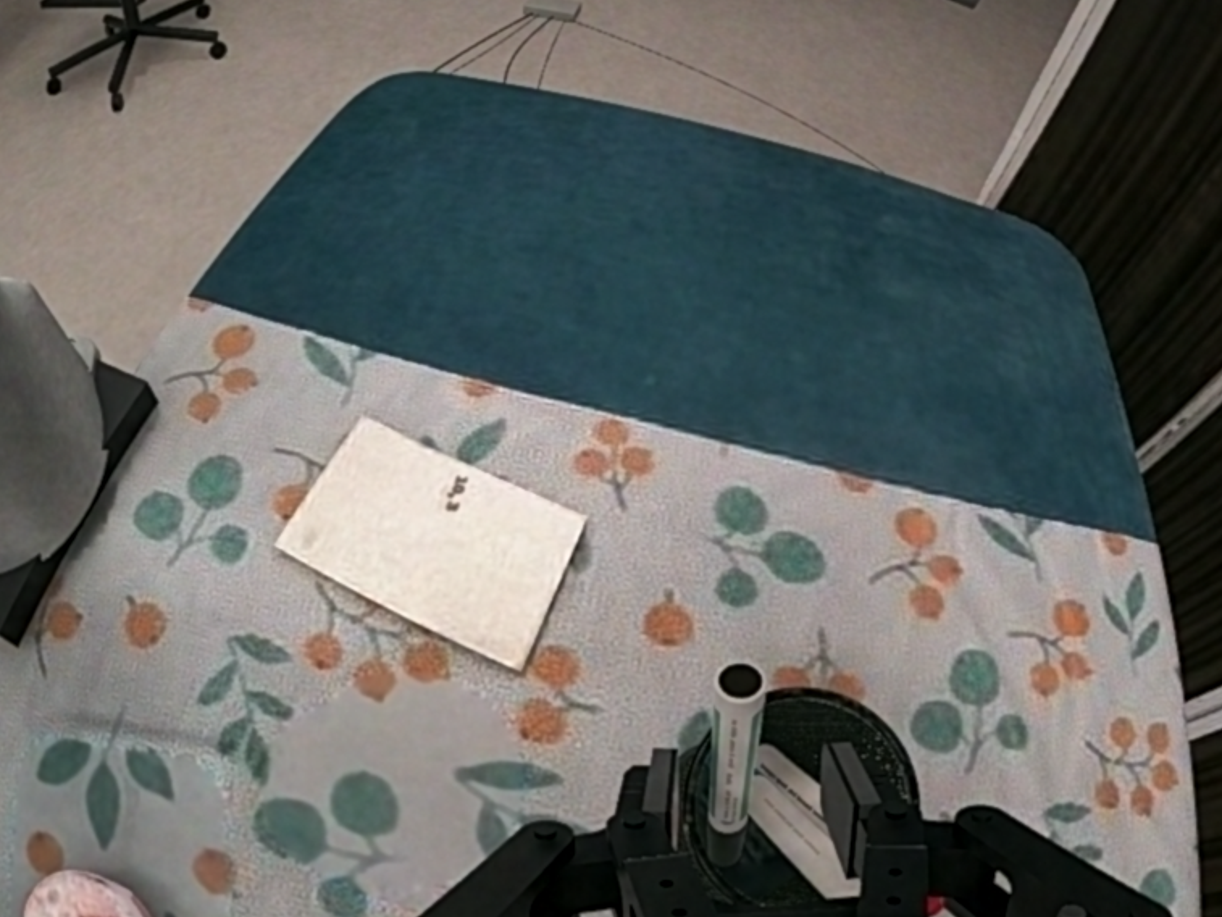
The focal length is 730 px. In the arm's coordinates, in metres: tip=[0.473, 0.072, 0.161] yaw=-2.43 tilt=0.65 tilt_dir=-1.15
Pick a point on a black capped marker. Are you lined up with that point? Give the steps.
Black capped marker: pixel (736, 706)
Going straight down, the gripper lands at: (657, 819)
Error right in the image ≈ 0.001 m
Error up in the image ≈ 0.027 m
Image right, in the arm's axes = (cos(yaw), sin(yaw)) = (cos(-2.43), sin(-2.43)) = (-0.757, -0.653)
Image up, in the arm's axes = (-sin(yaw), cos(yaw)) = (0.653, -0.757)
Move = error right × image right + error up × image up = 0.001 × (-0.757, -0.653) + 0.027 × (0.653, -0.757) = (0.017, -0.021) m
Goal = tip + move = (0.473, 0.072) + (0.017, -0.021) = (0.490, 0.051) m
Length of the move = √(0.017² + (-0.021)²) = 0.027 m
Lined up (within 0.02 m)? 0.027 ≥ 0.02, so no
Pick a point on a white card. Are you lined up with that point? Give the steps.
White card: pixel (473, 535)
Going straight down, the gripper lands at: (657, 819)
Error right in the image ≈ -0.098 m
Error up in the image ≈ 0.136 m
Image right, in the arm's axes = (cos(yaw), sin(yaw)) = (cos(-2.43), sin(-2.43)) = (-0.757, -0.653)
Image up, in the arm's axes = (-sin(yaw), cos(yaw)) = (0.653, -0.757)
Move = error right × image right + error up × image up = -0.098 × (-0.757, -0.653) + 0.136 × (0.653, -0.757) = (0.163, -0.039) m
Goal = tip + move = (0.473, 0.072) + (0.163, -0.039) = (0.636, 0.033) m
Length of the move = √(0.163² + (-0.039)²) = 0.168 m
Lined up (within 0.02 m)? 0.168 ≥ 0.02, so no
